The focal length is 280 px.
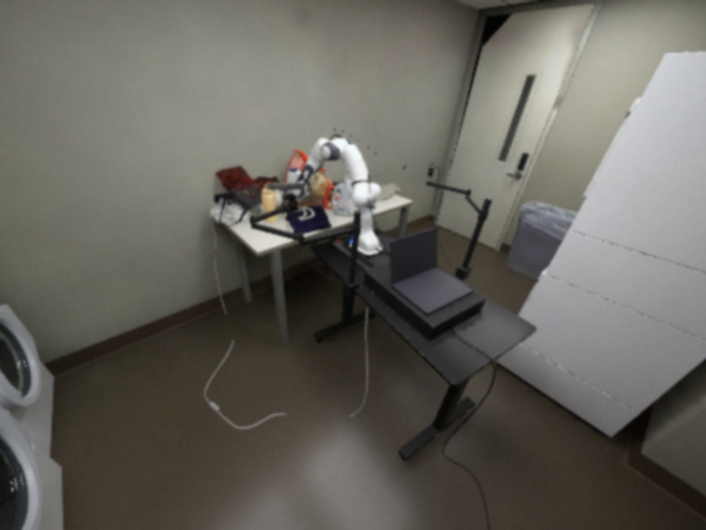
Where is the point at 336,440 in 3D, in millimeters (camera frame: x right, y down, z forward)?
(-115, 1056, 1679)

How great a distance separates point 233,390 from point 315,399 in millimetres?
574

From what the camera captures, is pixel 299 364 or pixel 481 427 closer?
pixel 481 427

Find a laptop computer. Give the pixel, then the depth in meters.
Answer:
(408, 271), 1.446 meters

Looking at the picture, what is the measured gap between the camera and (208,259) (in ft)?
7.343

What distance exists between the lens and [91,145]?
1460 mm

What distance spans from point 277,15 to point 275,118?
612mm

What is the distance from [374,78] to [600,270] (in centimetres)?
230.6

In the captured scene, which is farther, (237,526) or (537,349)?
(537,349)

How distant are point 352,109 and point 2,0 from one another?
2.122 m

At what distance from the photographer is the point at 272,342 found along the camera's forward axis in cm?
224.9

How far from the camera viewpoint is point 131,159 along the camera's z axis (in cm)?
161.0

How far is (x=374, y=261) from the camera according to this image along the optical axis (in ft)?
5.761

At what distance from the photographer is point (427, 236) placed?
4.798 feet

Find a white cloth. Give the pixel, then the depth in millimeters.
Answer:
[227, 217], 1966 millimeters

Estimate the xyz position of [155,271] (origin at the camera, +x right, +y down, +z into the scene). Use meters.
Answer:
(-1.499, 0.046, 1.987)

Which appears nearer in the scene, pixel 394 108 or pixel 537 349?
pixel 537 349

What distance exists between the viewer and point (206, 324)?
2.340 meters

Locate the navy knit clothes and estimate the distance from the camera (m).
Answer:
[309,221], 1.910 m

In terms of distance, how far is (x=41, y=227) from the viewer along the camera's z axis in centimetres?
145.8
